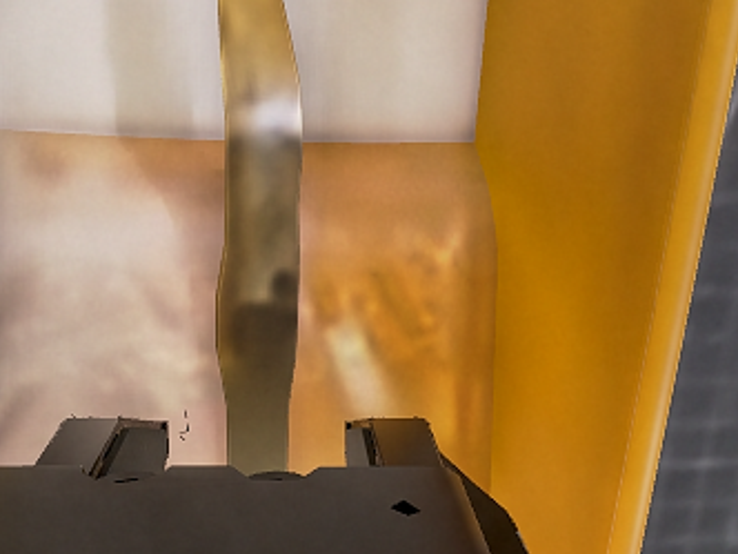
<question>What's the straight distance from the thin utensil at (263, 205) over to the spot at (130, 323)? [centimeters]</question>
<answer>2.9</answer>
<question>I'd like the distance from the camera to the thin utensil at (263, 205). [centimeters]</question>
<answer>13.5</answer>
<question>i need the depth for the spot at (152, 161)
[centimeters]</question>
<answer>14.2</answer>
